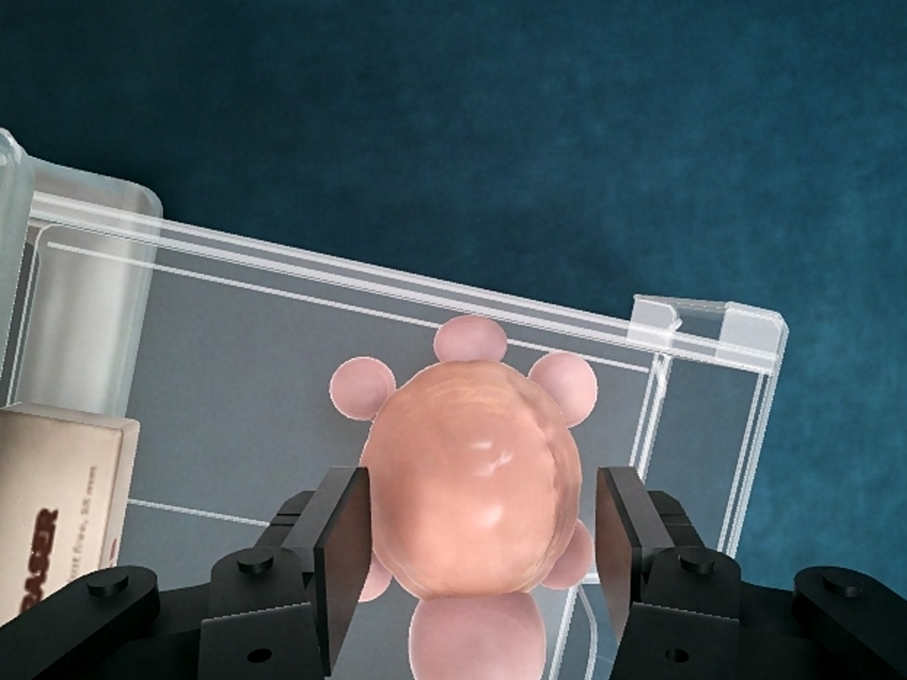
From the end effector fingertips to the surface at <824, 229> it is 11.5 centimetres.
From the end effector fingertips to the surface at <476, 370> it is 3.1 centimetres.
